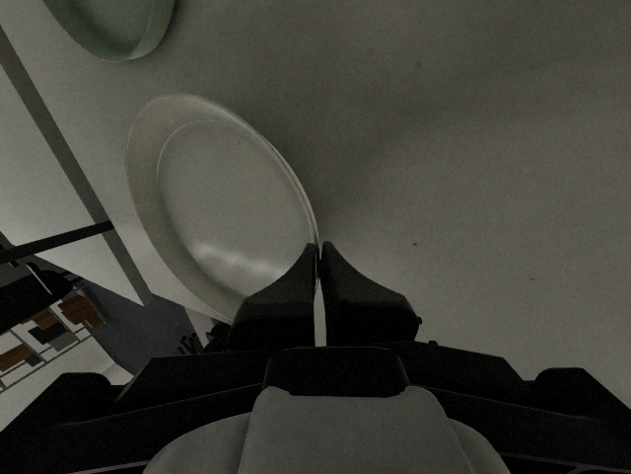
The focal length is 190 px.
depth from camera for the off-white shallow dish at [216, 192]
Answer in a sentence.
Measured from the camera, the off-white shallow dish at [216, 192] is 15.0 centimeters away.
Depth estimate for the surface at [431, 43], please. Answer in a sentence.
The picture puts the surface at [431, 43] at a depth of 10.6 centimeters.
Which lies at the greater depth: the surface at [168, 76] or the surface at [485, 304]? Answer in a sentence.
Comparing the surface at [485, 304] and the surface at [168, 76], the more distant object is the surface at [168, 76].
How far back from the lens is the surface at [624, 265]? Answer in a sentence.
From where the picture was taken, the surface at [624, 265] is about 11.4 centimeters away.
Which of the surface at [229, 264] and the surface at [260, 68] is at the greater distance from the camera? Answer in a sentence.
Of the pair the surface at [229, 264] and the surface at [260, 68], the one farther out is the surface at [229, 264].
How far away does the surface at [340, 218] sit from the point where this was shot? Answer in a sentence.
From the lens, the surface at [340, 218] is about 17.4 centimeters away.
